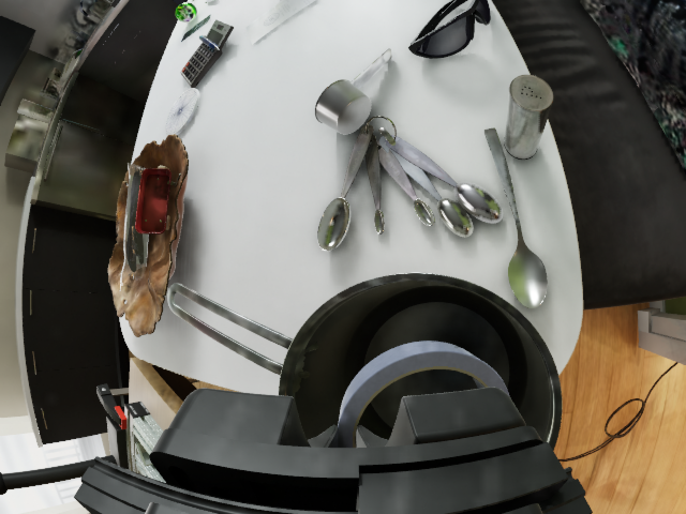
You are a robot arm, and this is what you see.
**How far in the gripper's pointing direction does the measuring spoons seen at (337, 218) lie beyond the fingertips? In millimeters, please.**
About 183 mm.

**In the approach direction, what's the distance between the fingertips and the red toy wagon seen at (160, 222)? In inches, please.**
About 10.7 in.

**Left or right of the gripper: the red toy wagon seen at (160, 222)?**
Left.

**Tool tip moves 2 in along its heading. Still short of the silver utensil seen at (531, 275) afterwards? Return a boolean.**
True

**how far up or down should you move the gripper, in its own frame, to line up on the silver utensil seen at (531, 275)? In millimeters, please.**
Up: 53 mm.

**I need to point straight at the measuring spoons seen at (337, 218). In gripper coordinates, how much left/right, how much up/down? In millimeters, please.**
Left: 9 mm / up: 78 mm.

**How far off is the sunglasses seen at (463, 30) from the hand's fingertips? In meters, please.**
About 0.356 m.

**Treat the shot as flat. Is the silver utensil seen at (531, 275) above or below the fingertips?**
Above.

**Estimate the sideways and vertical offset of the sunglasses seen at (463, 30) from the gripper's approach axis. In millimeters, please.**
Right: 120 mm / up: 284 mm.

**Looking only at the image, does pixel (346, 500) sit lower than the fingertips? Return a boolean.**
True.

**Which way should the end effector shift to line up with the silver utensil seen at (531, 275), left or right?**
Right.

